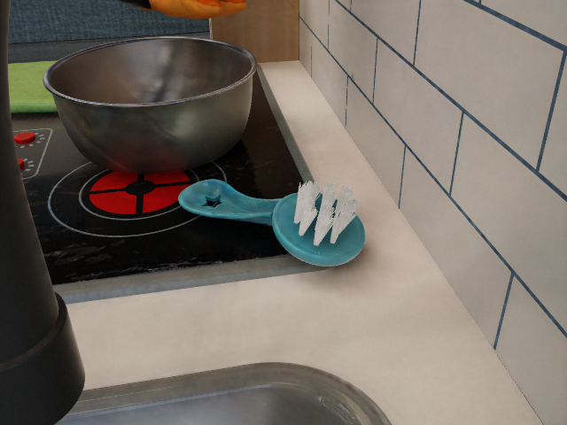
Prompt: camera to the metal container at <123, 113> distance pls
Spell it out.
Response: Twenty-eight centimetres

Prompt: what depth is the blue brush at <316, 230> at
Spell it out.
Response: Twenty-three centimetres

Prompt: Determine whether pixel <364, 294> or pixel <538, 287> is closer to the camera.
Response: Pixel <538, 287>

